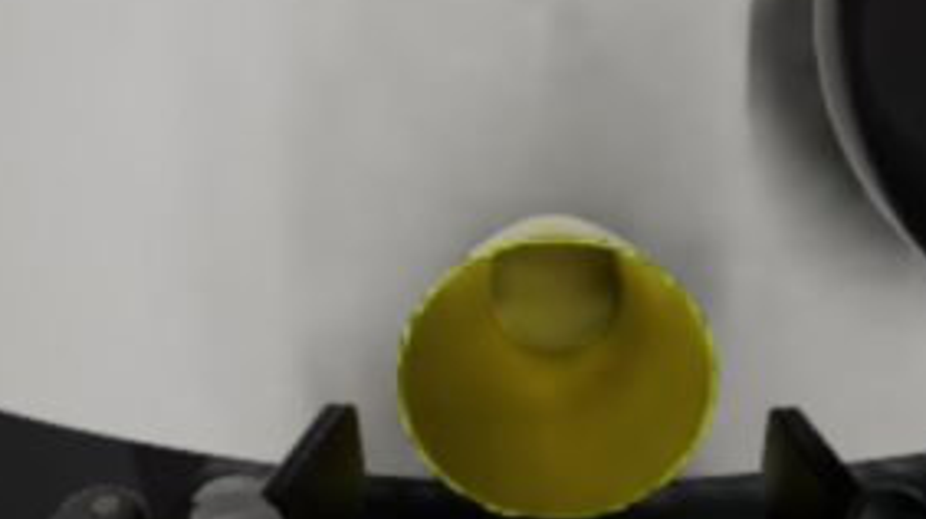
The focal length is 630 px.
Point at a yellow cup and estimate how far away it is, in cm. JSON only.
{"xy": [602, 369], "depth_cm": 20.8}
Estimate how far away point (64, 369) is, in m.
0.236
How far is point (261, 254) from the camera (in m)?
0.226
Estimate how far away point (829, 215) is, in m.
0.225
